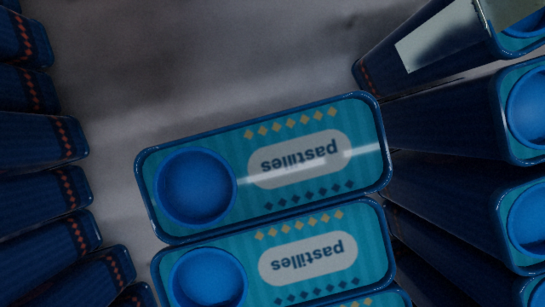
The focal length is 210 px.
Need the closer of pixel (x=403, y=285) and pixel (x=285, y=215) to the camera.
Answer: pixel (x=285, y=215)
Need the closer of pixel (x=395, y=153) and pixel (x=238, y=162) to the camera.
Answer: pixel (x=238, y=162)
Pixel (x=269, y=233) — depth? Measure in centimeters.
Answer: 7.1
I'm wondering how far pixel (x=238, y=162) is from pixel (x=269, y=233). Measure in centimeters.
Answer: 2.7
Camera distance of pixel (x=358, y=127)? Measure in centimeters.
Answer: 6.8
